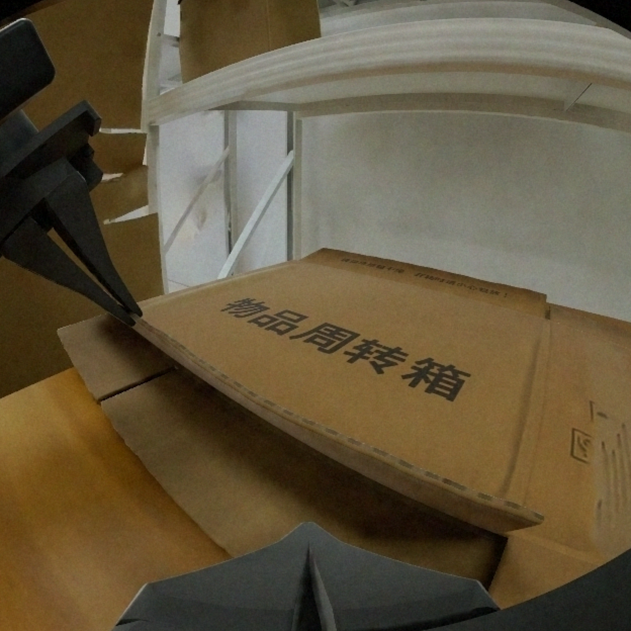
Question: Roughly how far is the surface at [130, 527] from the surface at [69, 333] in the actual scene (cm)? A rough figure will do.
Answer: 20 centimetres

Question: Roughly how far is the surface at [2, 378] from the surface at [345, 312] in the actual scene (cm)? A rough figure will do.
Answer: 58 centimetres

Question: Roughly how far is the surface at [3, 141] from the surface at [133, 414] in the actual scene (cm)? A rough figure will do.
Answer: 16 centimetres

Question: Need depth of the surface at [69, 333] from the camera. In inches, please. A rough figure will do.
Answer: 9 inches

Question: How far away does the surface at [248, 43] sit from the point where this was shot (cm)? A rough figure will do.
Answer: 43 centimetres

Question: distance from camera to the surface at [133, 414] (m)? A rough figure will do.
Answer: 0.17 metres

